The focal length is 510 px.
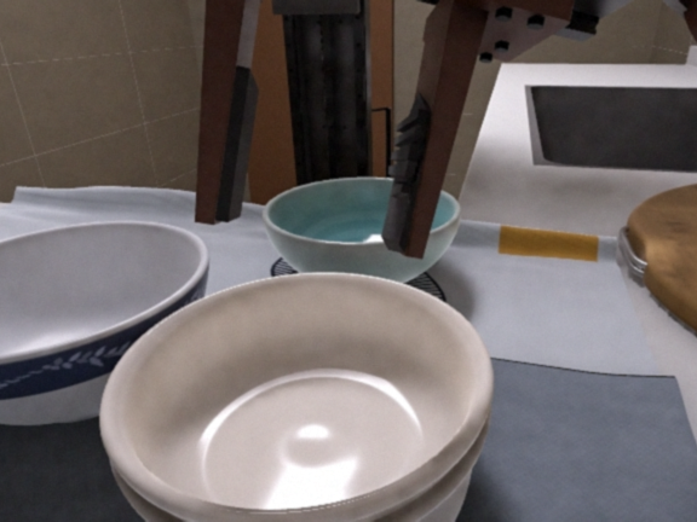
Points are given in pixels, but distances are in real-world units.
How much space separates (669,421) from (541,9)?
168 millimetres

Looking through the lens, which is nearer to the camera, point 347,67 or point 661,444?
point 661,444

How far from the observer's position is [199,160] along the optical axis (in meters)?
0.117

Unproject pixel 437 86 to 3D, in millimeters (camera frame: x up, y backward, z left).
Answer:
(42, -119, -21)

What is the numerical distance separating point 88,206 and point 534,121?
0.651 metres

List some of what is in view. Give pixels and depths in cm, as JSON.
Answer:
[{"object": "cream bowl", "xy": [392, 396], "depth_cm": 19.8}]

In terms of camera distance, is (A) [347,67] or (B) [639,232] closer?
(B) [639,232]

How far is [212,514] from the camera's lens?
113 millimetres

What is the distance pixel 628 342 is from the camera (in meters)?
0.250

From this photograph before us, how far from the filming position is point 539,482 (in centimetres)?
17.7

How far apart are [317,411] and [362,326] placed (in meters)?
0.041

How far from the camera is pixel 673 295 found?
0.268 metres

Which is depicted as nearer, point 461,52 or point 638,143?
point 461,52

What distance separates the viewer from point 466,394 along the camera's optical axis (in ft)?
0.545

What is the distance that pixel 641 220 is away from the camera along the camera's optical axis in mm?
354

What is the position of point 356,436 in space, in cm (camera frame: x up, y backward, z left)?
(-6.3, -18.0, -0.3)

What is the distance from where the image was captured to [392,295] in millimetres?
204

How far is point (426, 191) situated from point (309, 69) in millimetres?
843
